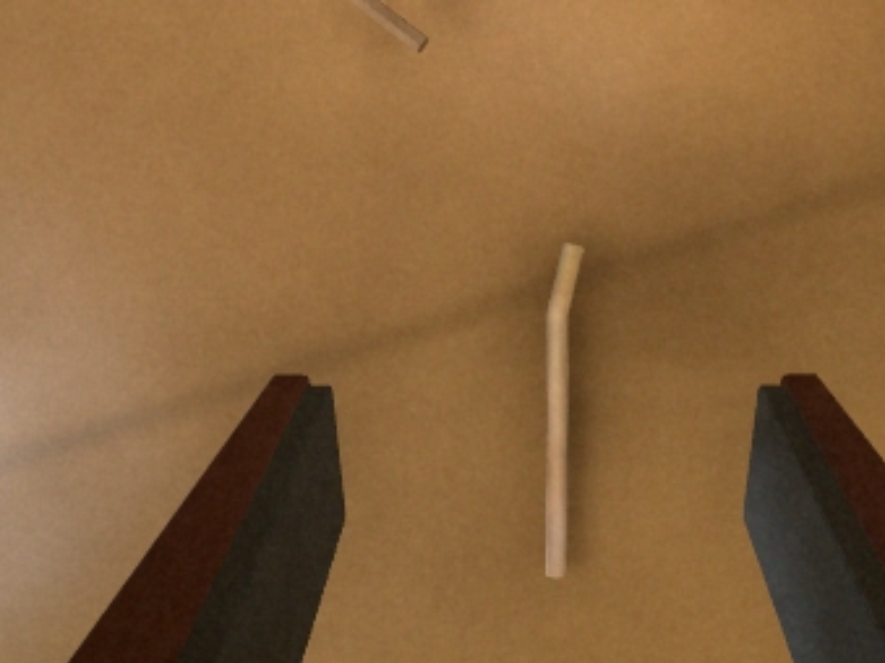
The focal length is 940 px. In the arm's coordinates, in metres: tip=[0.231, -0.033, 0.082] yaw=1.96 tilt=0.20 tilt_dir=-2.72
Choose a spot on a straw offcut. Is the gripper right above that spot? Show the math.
Straw offcut: at (567, 277)
Spot straight below the gripper: (542, 373)
Gap right in the picture ≈ 0.003 m
Gap up in the picture ≈ 0.016 m
Picture right, in the arm's axes = (cos(yaw), sin(yaw)) = (cos(1.96), sin(1.96)) = (-0.379, 0.925)
Picture up, in the arm's axes = (-sin(yaw), cos(yaw)) = (-0.925, -0.379)
Move = gap right × picture right + gap up × picture up = 0.003 × (-0.379, 0.925) + 0.016 × (-0.925, -0.379) = (-0.016, -0.003) m
Target = tip + move = (0.231, -0.033) + (-0.016, -0.003) = (0.215, -0.036) m
Distance to move = √((-0.016)² + (-0.003)²) = 0.016 m
Lined up (within 0.02 m)? 0.016 < 0.02, so yes
